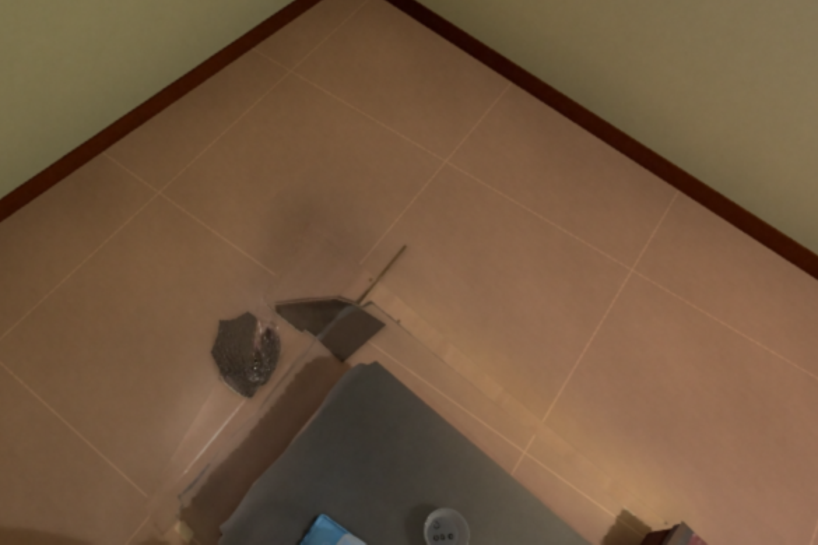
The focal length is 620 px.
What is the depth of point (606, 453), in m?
1.927
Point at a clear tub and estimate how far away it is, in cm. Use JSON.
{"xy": [446, 516], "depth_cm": 167.1}
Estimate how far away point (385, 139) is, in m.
2.515
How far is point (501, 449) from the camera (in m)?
1.930
